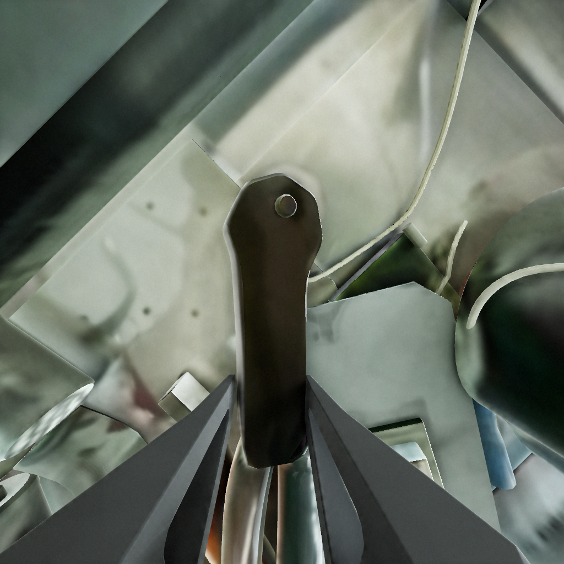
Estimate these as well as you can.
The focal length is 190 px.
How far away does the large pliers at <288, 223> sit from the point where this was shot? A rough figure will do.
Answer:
Looks like 4 inches.
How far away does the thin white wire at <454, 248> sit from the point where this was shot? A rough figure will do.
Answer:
Looks like 4 inches.
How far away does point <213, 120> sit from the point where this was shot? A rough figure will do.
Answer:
Looks like 5 inches.
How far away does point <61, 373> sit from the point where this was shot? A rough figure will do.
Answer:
Looks like 4 inches.
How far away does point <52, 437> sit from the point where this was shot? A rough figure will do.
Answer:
Looks like 4 inches.
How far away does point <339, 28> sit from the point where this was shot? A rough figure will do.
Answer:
Looks like 5 inches.
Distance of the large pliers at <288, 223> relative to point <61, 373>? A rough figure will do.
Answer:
Around 5 inches, point to point.
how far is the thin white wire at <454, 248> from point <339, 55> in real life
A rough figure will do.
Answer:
Close to 6 inches.
